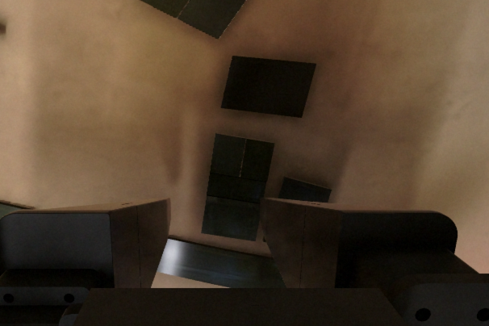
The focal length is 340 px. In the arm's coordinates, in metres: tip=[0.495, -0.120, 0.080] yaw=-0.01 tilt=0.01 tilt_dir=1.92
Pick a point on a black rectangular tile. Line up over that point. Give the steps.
Black rectangular tile: pixel (273, 77)
Where the gripper would land: (214, 194)
Error right in the picture ~ 0.027 m
Error up in the picture ~ 0.057 m
Picture right, in the arm's axes = (cos(yaw), sin(yaw)) = (cos(-0.01), sin(-0.01)) = (1.000, -0.010)
Picture up, in the arm's axes = (-sin(yaw), cos(yaw)) = (0.010, 1.000)
Move = error right * picture right + error up * picture up = 0.027 * (1.000, -0.010) + 0.057 * (0.010, 1.000) = (0.028, 0.057) m
Target = tip + move = (0.495, -0.120) + (0.028, 0.057) = (0.523, -0.063) m
Distance to move = sqrt(0.028**2 + 0.057**2) = 0.064 m
Lined up already (within 0.02 m)? 0.064 >= 0.02, so no
